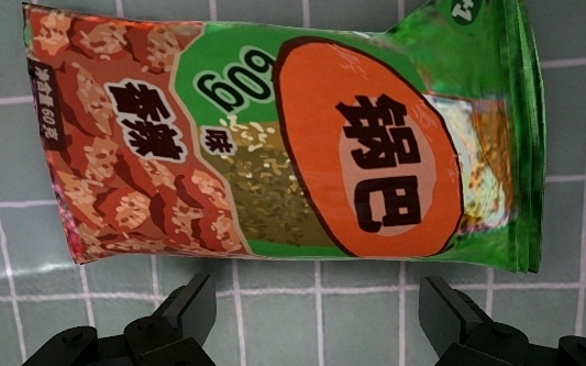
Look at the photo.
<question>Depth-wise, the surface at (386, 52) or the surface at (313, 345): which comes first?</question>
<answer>the surface at (386, 52)</answer>
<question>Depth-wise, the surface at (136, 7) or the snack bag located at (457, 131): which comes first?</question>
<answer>the snack bag located at (457, 131)</answer>
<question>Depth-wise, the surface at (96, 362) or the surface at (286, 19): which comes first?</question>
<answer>the surface at (96, 362)</answer>
